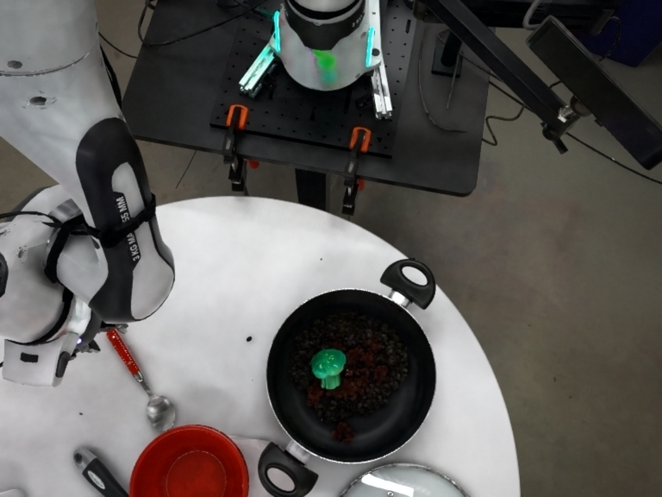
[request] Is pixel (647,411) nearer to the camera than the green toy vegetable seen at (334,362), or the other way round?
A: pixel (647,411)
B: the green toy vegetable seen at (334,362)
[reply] B
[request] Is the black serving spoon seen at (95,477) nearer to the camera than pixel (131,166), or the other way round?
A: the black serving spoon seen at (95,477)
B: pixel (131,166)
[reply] B
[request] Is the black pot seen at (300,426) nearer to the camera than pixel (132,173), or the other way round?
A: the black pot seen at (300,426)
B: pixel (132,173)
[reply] B
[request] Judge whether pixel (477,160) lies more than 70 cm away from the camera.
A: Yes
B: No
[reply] A
